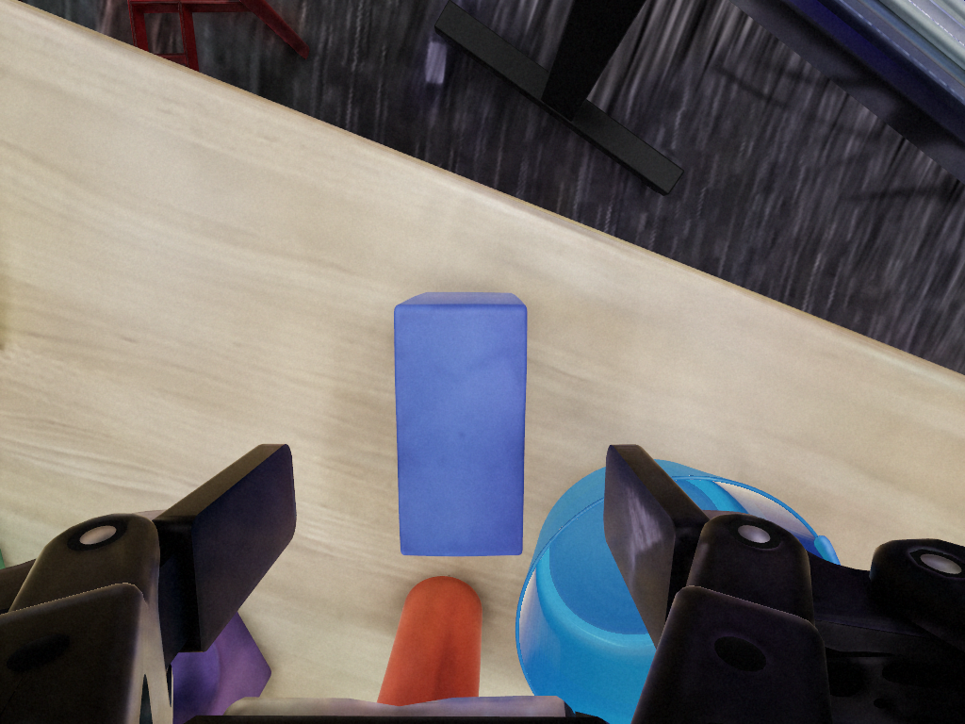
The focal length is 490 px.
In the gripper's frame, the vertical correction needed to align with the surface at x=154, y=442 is 2.8 cm down.
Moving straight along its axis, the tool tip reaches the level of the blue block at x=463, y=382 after 2.1 cm.
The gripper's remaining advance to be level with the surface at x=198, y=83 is 9.8 cm.
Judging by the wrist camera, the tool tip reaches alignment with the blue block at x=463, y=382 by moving up.
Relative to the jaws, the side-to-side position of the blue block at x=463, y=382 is 0.2 cm right.
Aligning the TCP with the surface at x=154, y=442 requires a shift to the left.
